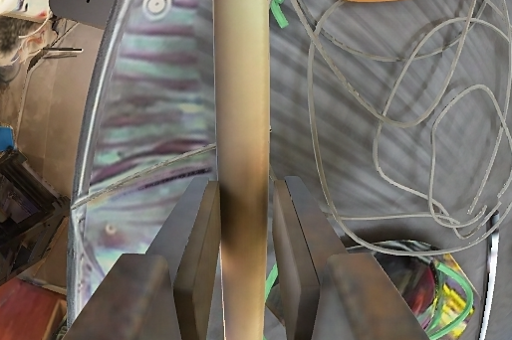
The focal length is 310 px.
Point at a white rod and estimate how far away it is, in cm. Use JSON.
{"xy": [485, 317], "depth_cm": 19.0}
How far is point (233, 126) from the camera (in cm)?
7.6
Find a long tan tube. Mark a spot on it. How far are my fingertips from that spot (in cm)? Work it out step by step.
Where the fingertips would meet: at (246, 207), depth: about 8.9 cm
Long tan tube: at (235, 34), depth: about 6.8 cm
Ahead = object depth - fingertip depth = 6.8 - 8.9 = -2.1 cm
Right of the fingertips: about -0.3 cm
Down from the fingertips: about -4.3 cm
Distance = sqrt(ahead^2 + right^2 + down^2) = sqrt((-2.1)^2 + (-0.3)^2 + (-4.3)^2) = 4.8 cm
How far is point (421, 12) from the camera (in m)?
0.123
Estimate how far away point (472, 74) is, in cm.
13.2
